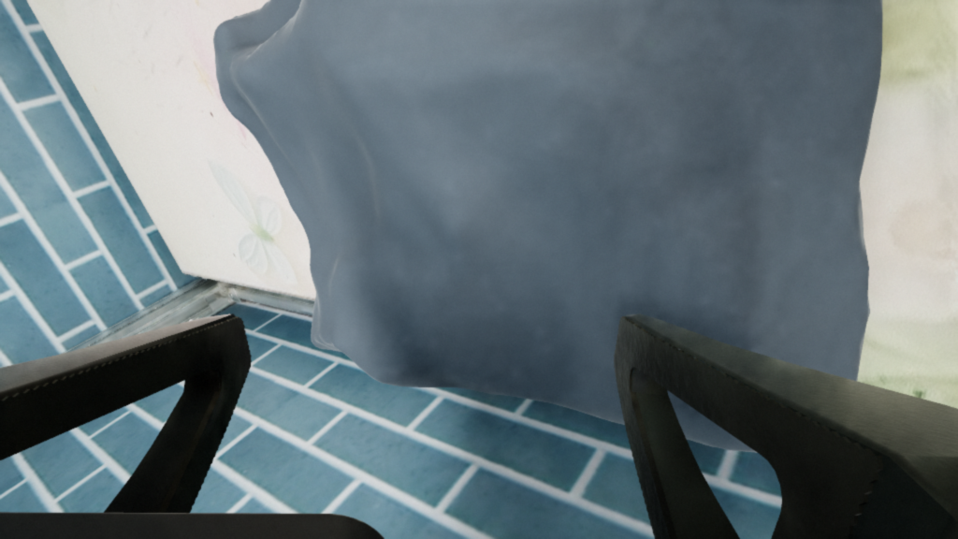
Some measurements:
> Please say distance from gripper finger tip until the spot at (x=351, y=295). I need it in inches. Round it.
5 in
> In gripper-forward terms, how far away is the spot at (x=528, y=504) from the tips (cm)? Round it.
10 cm
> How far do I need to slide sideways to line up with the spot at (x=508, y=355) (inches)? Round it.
1 in right
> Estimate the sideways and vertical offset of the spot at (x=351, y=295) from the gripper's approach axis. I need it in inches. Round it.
2 in left, 2 in down
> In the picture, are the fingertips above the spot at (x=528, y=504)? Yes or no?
Yes
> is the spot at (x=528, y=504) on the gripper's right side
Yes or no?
Yes
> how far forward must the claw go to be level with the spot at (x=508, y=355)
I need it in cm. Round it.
8 cm
